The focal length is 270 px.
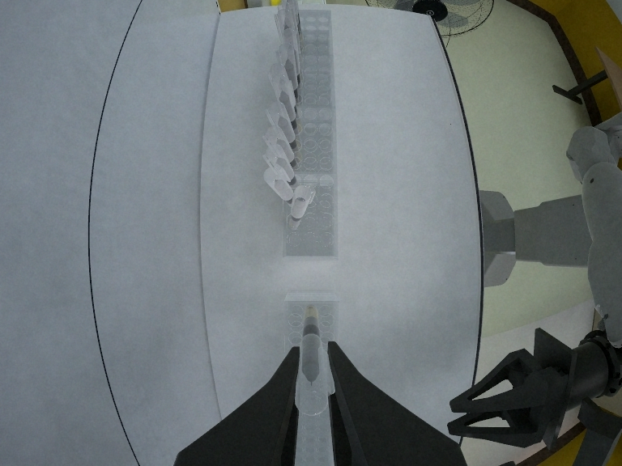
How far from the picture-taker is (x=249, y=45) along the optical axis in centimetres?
30.7

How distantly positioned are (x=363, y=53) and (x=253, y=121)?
179mm

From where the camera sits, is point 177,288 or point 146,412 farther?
point 177,288

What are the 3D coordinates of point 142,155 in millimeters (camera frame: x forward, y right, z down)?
(168, -125, -58)

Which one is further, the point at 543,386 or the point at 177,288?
the point at 177,288

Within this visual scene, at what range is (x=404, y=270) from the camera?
0.965ft

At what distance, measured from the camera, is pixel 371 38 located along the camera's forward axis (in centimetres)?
31.0

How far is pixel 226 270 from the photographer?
0.29 metres

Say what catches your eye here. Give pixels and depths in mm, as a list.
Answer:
- pen (321, 387): 73 mm

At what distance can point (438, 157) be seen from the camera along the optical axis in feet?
0.99

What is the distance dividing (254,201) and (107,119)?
189 millimetres

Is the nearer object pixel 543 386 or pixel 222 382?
pixel 543 386

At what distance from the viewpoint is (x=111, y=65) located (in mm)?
112

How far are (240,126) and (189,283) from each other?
0.623ft

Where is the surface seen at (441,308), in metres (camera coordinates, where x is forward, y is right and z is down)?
(0.293, 0.159, 0.092)

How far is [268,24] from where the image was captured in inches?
12.17

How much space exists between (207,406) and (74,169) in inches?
10.89

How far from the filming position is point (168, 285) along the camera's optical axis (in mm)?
206
